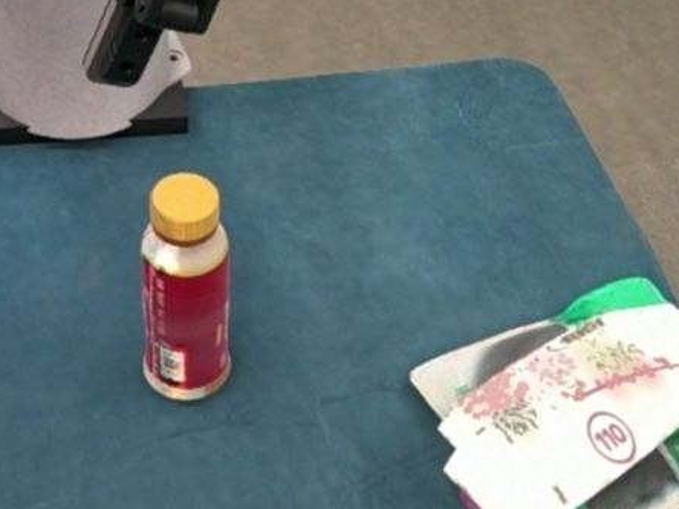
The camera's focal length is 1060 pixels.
### Find out if the red bottle at pixel (x=175, y=278) is farther than 56 inches from the camera
Answer yes or no.
No.

### dist the spot at pixel (x=484, y=83) to the spot at pixel (x=63, y=156), in inches?
~14.5 inches.

### Please report the distance between the lens and the spot at pixel (x=63, y=156). (Unit: inches)
~32.8 inches.

### How far does the camera sit from the spot at pixel (x=432, y=352), in inches?
~29.3 inches.

### depth from camera for the spot at pixel (x=57, y=259)
(Unit: inches)
~30.2 inches.

